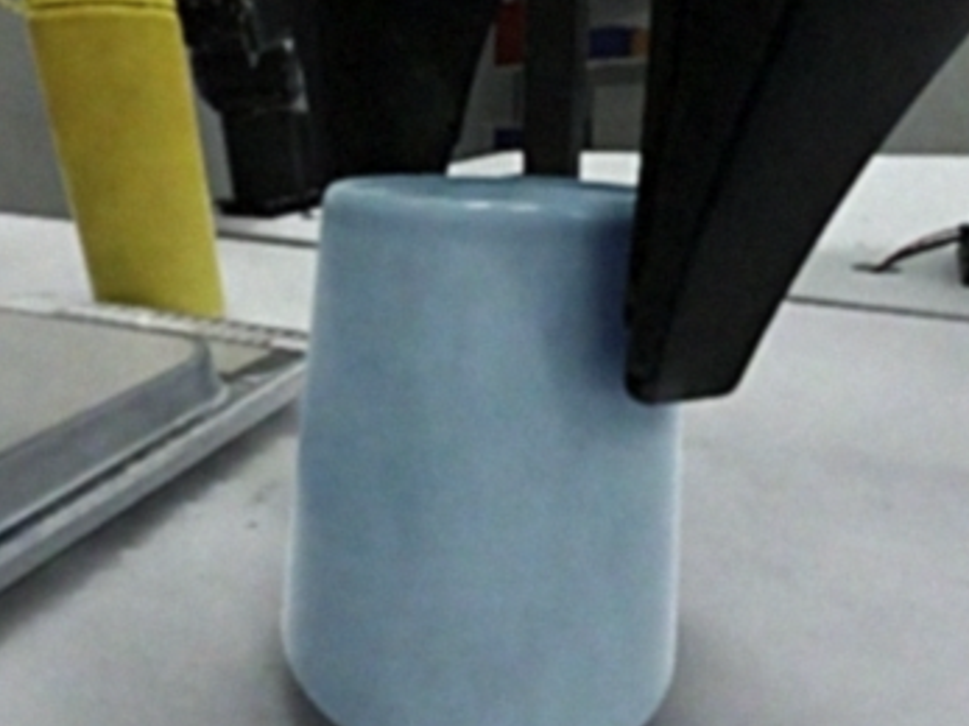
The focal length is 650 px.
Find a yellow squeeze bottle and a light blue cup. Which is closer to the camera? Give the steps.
Yellow squeeze bottle: at (124, 132), depth ≈ 27.8 cm
Light blue cup: at (414, 540), depth ≈ 8.9 cm
Comparison: 8.9 < 27.8
Closer: light blue cup
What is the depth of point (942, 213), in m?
0.517
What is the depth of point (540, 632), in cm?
9.0
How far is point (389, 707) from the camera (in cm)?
9.6
